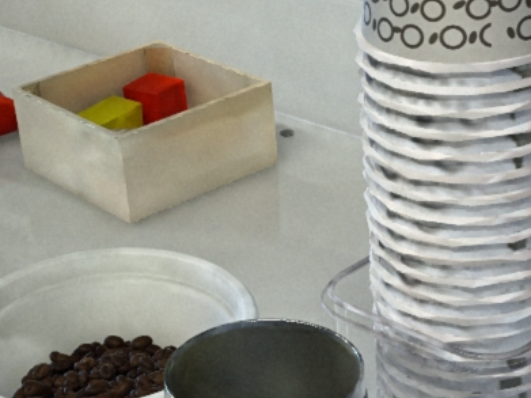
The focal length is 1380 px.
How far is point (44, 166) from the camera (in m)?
0.98
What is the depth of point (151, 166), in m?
0.92
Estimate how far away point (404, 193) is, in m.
0.56
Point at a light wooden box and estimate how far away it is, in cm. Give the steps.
Position in the image: (154, 184)
Edges: (30, 169), (271, 89)
Size in pixels = √((271 - 30)² + (169 - 89)²) = 254 px
Physical size ≈ 18.4 cm
Depth = focal length × physical size / size in pixels = 1380 × 18.4 / 254 = 100.0 cm
